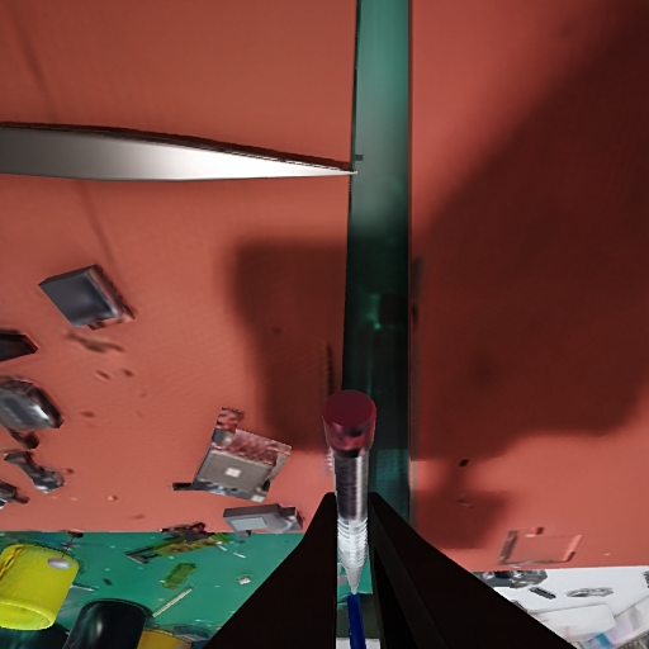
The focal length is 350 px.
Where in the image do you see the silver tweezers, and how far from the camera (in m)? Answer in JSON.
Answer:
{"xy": [56, 143], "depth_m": 0.067}

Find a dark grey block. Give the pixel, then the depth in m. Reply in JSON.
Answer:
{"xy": [98, 304], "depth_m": 0.089}

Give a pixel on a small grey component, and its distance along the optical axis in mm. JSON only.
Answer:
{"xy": [23, 406], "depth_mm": 111}

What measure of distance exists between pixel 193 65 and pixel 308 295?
0.05 m

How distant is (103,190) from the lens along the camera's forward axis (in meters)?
0.08

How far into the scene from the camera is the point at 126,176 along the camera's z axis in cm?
6.9

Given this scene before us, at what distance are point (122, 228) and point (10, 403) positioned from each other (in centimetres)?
7.5

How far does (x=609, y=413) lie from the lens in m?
0.12

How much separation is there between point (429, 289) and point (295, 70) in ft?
0.18

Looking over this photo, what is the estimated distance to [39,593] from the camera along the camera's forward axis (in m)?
0.17

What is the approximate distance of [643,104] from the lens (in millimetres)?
66

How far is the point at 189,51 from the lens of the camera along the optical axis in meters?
0.06

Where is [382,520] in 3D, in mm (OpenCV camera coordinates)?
(14, 47, 86)

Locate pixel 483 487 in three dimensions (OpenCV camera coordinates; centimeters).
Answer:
(6.3, 6.5, 14.1)

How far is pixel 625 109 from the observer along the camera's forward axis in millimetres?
67

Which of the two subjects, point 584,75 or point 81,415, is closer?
point 584,75

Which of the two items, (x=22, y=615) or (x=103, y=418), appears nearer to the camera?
(x=103, y=418)

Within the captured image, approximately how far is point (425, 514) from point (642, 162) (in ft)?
0.47

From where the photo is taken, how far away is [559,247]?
83mm
